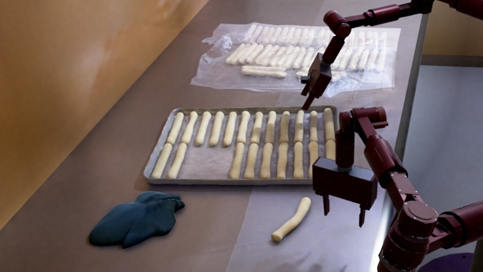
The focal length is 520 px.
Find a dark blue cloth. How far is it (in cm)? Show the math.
Pixel: (156, 222)
Edge pixels: (89, 235), (184, 203)
Size in pixels = √((184 - 89)² + (235 - 203)²) = 100 px
Physical size ≈ 30.1 cm
Distance from the camera = focal length × physical size / size in pixels = 520 × 30.1 / 100 = 156.5 cm
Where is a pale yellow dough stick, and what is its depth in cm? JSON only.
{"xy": [283, 229], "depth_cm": 149.9}
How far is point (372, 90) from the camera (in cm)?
216.9
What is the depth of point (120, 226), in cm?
155.8
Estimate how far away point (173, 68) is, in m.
2.531
